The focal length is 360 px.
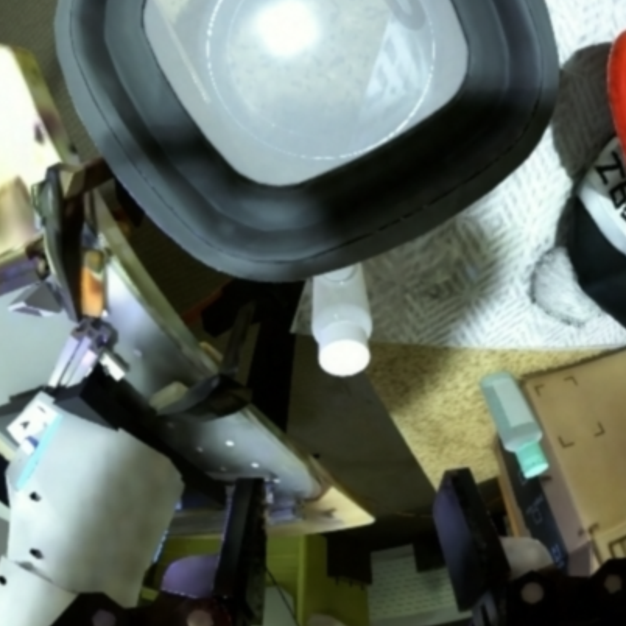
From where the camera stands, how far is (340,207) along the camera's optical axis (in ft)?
0.441

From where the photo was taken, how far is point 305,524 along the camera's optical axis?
0.483 m

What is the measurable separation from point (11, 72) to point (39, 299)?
16.1cm

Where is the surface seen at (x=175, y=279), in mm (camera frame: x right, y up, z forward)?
(-527, 114, 1295)

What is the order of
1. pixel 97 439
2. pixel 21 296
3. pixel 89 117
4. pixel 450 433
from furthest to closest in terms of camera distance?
pixel 450 433 > pixel 97 439 > pixel 21 296 > pixel 89 117

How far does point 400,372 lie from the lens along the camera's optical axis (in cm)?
32.5

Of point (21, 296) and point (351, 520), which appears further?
point (351, 520)

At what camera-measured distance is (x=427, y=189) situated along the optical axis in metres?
0.118

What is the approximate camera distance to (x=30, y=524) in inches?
6.78

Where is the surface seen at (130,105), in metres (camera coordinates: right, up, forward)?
(-0.072, 0.076, 0.107)

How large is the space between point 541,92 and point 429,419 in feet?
1.139

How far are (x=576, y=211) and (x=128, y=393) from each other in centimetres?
39.1

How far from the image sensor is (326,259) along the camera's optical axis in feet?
0.440

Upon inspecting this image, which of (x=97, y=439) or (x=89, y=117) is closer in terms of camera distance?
(x=89, y=117)

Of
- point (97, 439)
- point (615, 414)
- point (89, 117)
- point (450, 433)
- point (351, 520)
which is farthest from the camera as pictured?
point (351, 520)

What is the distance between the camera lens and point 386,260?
0.818ft

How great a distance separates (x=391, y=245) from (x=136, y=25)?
0.432ft

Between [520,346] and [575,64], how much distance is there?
252 millimetres

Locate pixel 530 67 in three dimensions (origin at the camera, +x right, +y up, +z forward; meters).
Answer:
(0.080, 0.084, 0.089)

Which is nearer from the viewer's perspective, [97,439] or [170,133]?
[170,133]

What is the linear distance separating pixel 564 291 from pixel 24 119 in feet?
1.303

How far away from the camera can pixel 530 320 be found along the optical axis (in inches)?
11.28

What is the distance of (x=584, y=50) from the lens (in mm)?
145
